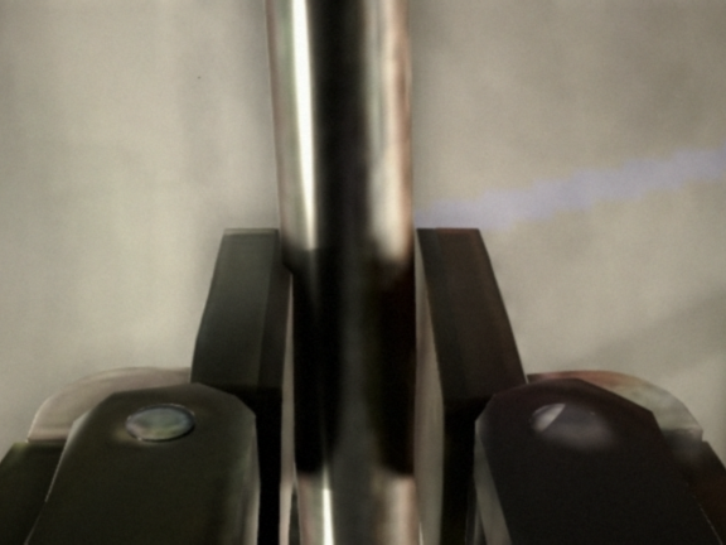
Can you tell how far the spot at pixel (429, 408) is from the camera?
Maybe 9.5 centimetres.
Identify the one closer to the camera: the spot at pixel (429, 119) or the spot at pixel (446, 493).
the spot at pixel (446, 493)
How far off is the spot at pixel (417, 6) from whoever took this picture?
Looks like 13.0 centimetres.
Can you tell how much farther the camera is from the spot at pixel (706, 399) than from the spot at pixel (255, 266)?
About 7.4 centimetres further away.
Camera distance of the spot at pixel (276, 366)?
About 8.3 centimetres from the camera.
